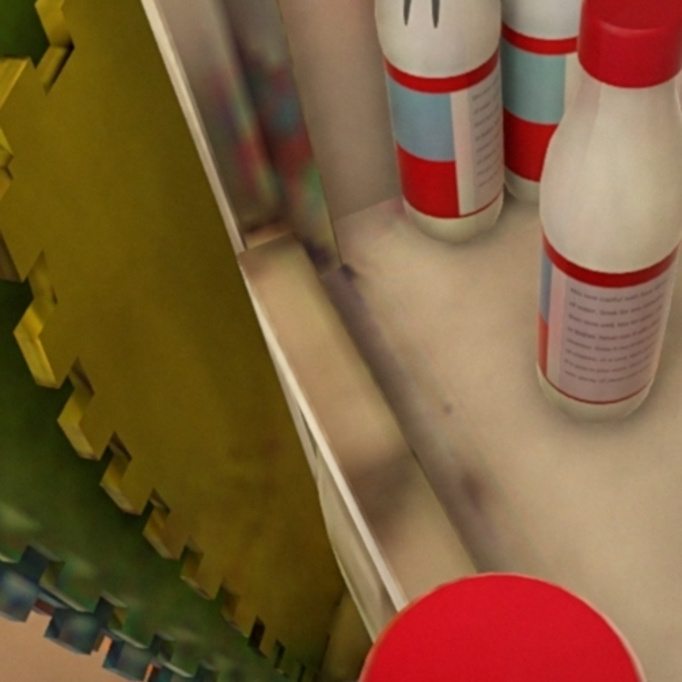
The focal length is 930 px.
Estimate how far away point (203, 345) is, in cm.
48.1
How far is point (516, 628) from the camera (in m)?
0.081
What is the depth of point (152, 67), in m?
0.386
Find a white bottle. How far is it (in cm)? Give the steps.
Position in the image: (617, 209)
Edge pixels: (540, 243), (679, 253)
Apparent size = √((679 − 540)² + (253 − 243)²) = 139 px
Actual size ≈ 3.8 cm
Distance from the camera = focal length × actual size / apparent size = 930 × 3.8 / 139 = 25.4 cm
